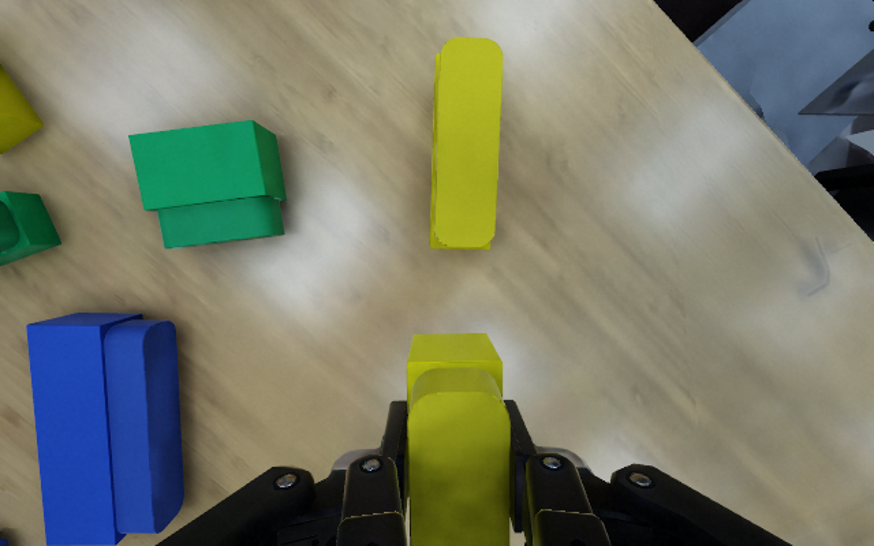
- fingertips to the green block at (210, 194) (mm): 167
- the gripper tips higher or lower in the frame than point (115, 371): lower
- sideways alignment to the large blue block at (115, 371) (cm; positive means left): 18.0
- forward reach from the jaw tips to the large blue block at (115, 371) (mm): 70
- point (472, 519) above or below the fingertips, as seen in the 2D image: below
